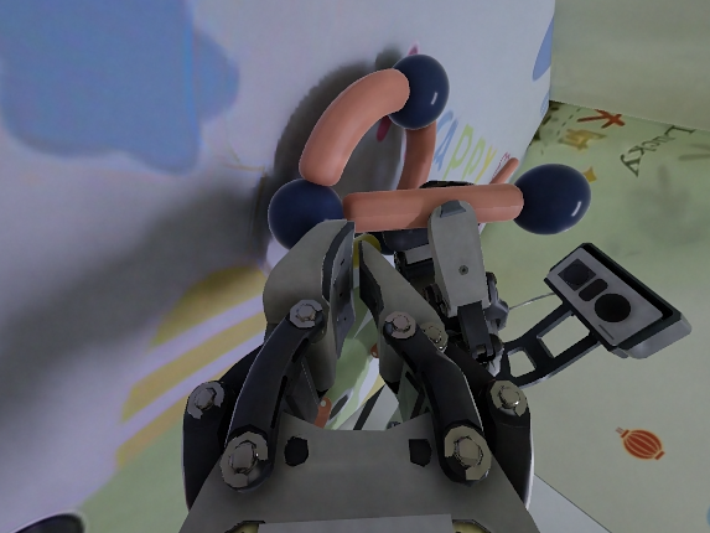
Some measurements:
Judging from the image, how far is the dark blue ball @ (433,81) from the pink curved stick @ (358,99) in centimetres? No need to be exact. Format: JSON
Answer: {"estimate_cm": 5}
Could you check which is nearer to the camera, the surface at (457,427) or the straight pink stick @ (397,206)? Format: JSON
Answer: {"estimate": "surface at (457,427)"}
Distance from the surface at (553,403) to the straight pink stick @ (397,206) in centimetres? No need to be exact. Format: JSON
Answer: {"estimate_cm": 72}
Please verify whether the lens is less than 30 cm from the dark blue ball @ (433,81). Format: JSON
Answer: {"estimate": true}
